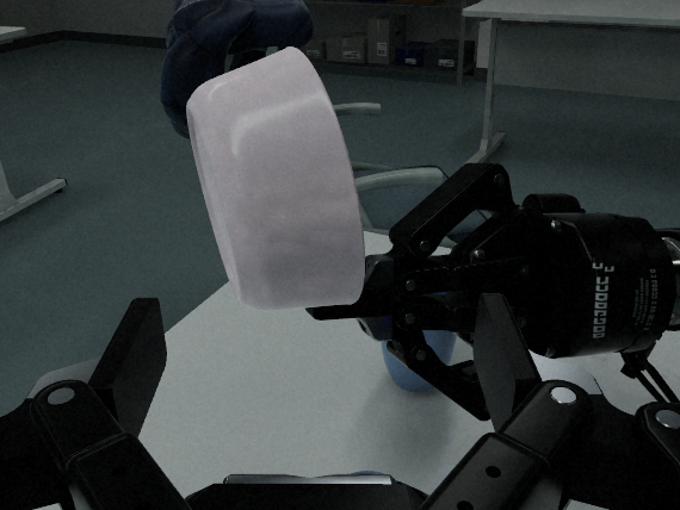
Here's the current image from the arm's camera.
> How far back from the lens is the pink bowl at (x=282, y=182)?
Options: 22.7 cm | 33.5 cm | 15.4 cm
22.7 cm
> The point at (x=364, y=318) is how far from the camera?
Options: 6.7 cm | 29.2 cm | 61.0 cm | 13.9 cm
29.2 cm
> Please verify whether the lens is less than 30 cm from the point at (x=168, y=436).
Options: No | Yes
No
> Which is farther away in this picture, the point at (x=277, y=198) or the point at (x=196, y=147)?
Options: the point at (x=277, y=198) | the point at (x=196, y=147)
the point at (x=196, y=147)
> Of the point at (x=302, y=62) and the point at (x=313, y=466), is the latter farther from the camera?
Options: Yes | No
Yes
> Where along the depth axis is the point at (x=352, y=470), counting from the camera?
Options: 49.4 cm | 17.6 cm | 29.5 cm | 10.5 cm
49.4 cm
